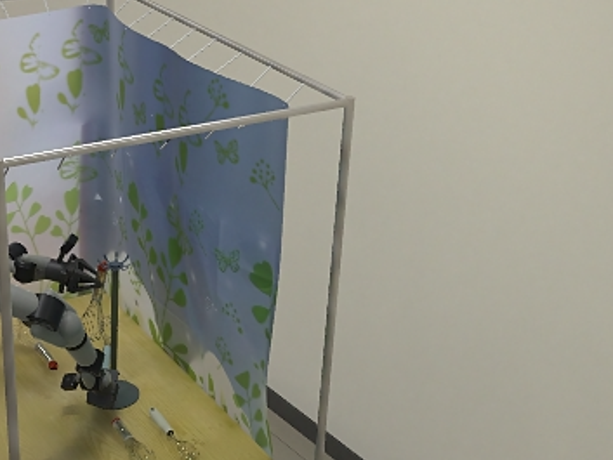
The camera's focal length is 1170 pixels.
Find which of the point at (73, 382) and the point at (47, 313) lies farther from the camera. The point at (73, 382).
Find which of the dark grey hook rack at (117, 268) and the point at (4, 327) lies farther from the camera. The dark grey hook rack at (117, 268).
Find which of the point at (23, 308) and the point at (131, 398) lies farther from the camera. The point at (131, 398).
